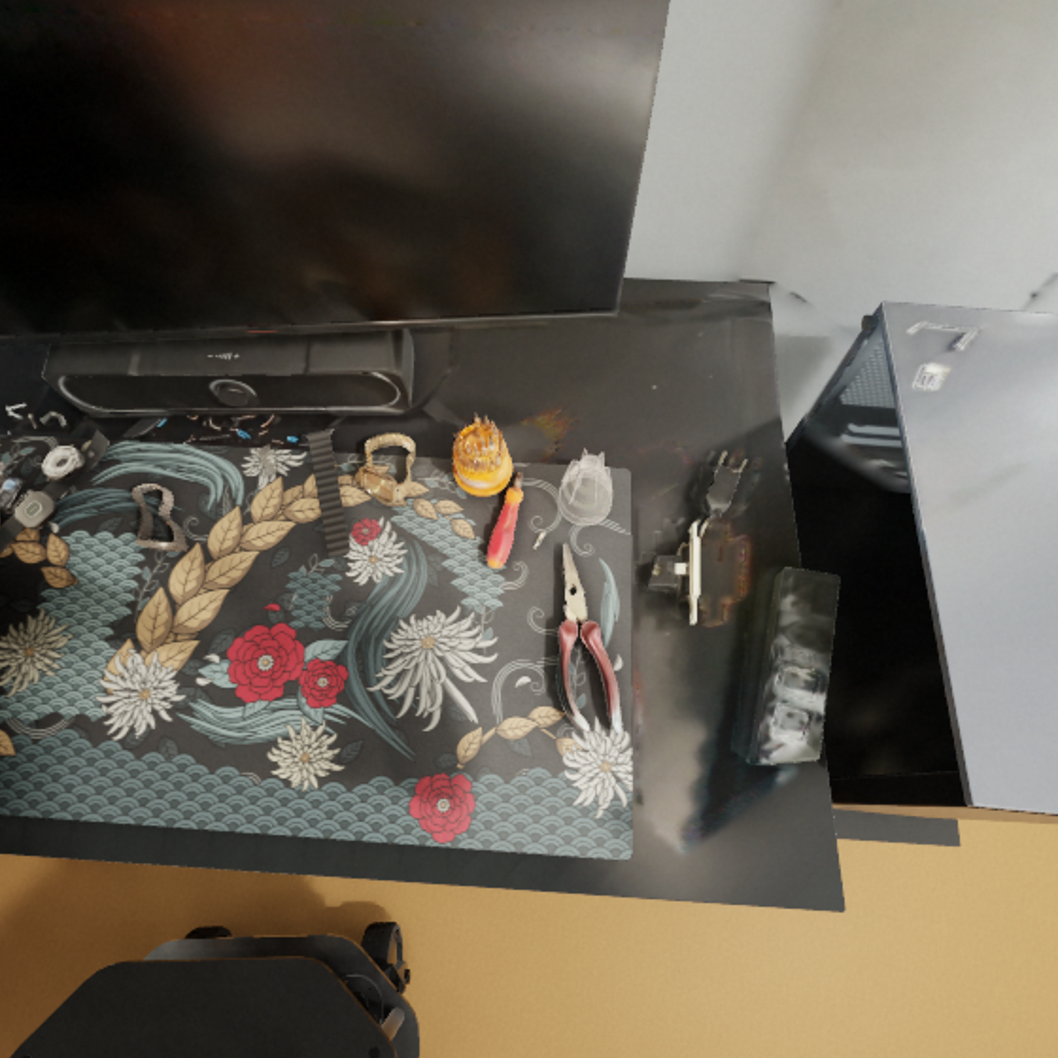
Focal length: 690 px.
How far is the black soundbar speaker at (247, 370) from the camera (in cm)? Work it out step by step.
Physical size ≈ 33.2 cm
Edges: (43, 372), (413, 369)
Size in pixels = √((413 - 43)² + (372 - 369)²) = 370 px
Distance = focal length · physical size / size in pixels = 690 · 33.2 / 370 = 61.9 cm
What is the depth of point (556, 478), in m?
0.656
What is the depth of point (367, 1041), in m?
0.804
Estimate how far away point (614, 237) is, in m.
0.530
